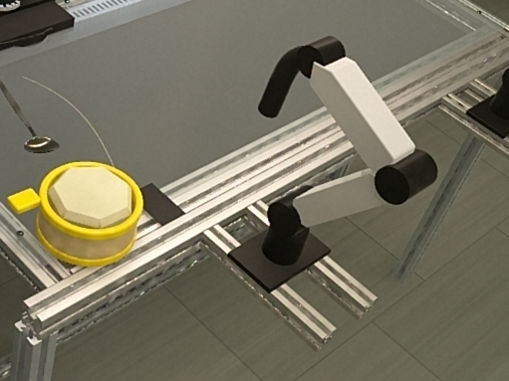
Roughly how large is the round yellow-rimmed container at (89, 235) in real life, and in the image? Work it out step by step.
Real span ~ 14.5 cm
Edge pixels: (52, 170), (123, 256)
Span in the image = sqrt((123 - 52)**2 + (256 - 170)**2) = 112 px
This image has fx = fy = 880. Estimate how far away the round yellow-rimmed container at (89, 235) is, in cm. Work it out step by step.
Depth = focal length * real span / span in the image = 880 * 14.5 / 112 = 113.9 cm
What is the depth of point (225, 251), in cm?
118.7
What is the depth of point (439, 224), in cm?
214.9
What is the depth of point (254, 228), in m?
1.262
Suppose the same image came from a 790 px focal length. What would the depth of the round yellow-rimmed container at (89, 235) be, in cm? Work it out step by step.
Depth = focal length * real span / span in the image = 790 * 14.5 / 112 = 102.3 cm
